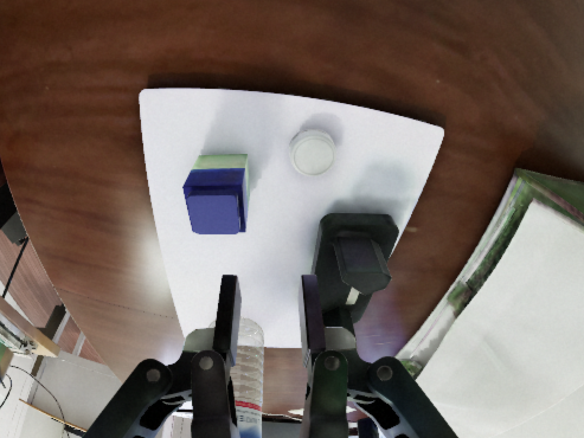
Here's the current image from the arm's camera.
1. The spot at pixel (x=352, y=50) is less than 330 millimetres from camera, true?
Yep
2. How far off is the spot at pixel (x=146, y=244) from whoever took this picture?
216 millimetres
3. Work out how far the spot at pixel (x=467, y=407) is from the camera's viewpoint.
264 millimetres
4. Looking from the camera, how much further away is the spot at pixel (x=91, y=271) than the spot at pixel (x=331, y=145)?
83 millimetres
